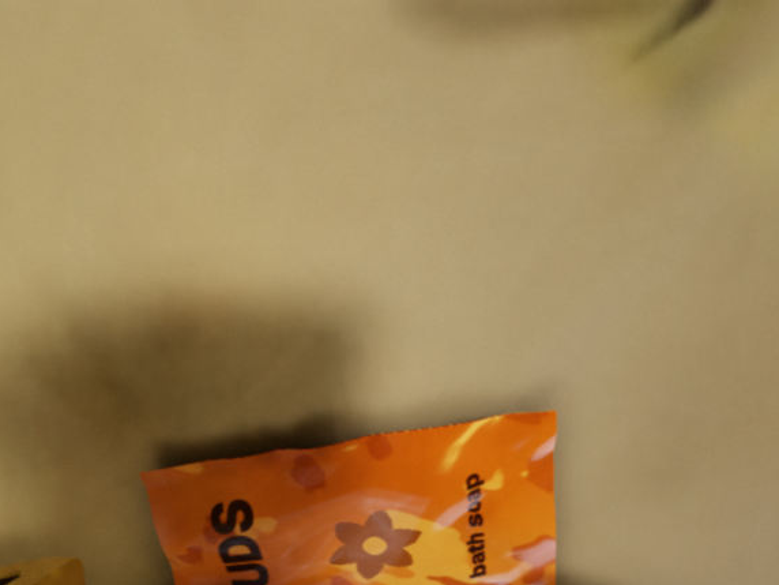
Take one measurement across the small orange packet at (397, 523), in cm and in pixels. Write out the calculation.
True span ≈ 7.9 cm
Edge pixels: (167, 559), (554, 500)
Span in the image = √((554 − 167)² + (559 − 500)²) = 391 px
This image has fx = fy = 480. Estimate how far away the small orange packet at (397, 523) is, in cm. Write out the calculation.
Depth = focal length × true span ÷ span in the image = 480 × 7.9 ÷ 391 = 9.7 cm
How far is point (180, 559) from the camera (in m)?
0.10
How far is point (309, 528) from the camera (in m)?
0.10
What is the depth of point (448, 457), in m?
0.09
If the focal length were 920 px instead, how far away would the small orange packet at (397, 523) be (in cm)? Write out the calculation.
Depth = focal length × true span ÷ span in the image = 920 × 7.9 ÷ 391 = 18.6 cm
